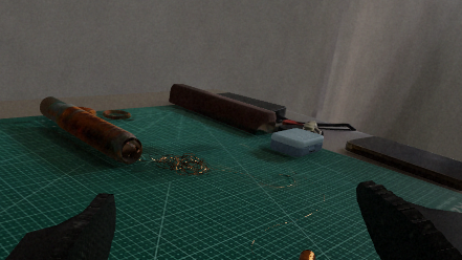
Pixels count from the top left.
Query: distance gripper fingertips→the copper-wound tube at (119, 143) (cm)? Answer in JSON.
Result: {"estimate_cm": 28.5}
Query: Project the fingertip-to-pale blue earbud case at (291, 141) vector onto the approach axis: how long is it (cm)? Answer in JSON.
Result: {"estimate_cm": 36.1}
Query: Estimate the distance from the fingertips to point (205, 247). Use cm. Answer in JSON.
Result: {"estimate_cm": 16.1}
